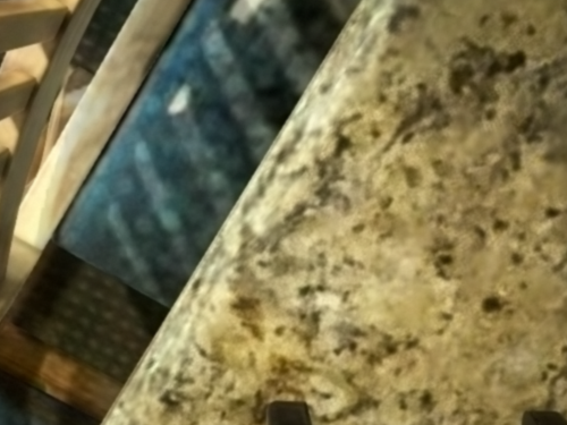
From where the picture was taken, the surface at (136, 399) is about 30.8 cm away.
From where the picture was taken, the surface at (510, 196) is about 28.6 cm away.
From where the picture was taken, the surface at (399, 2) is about 26.7 cm away.
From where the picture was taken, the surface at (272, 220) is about 28.5 cm away.
